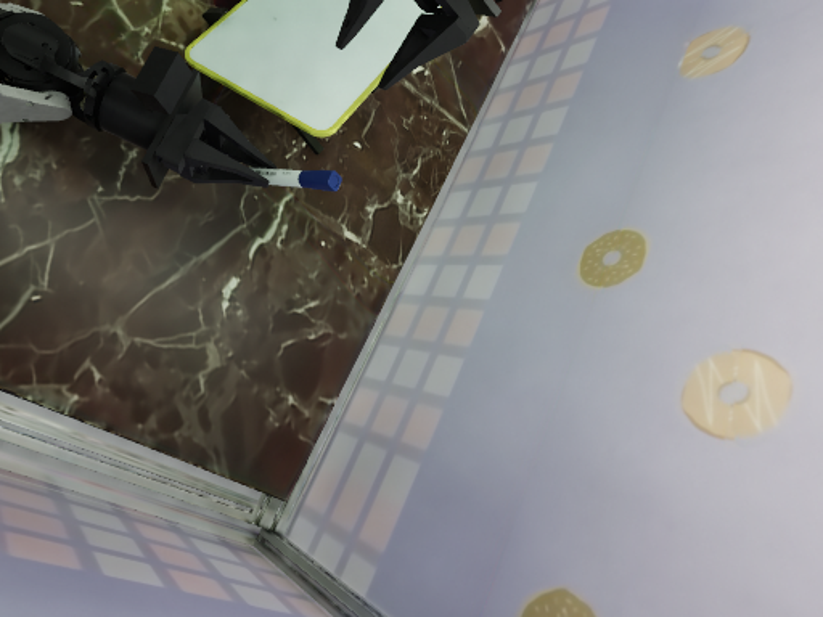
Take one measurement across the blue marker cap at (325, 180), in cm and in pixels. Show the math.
True size ≈ 4.2 cm
Endpoints: (298, 180), (342, 180)
Size in the image = 342 - 298 = 44 px
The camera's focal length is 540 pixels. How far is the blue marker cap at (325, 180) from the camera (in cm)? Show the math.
Depth = focal length × true size / size in the image = 540 × 4.2 / 44 = 51.5 cm
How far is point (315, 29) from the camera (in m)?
0.681
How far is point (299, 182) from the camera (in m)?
0.509
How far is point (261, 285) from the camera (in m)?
0.750
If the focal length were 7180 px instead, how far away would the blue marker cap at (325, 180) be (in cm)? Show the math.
Depth = focal length × true size / size in the image = 7180 × 4.2 / 44 = 685.4 cm
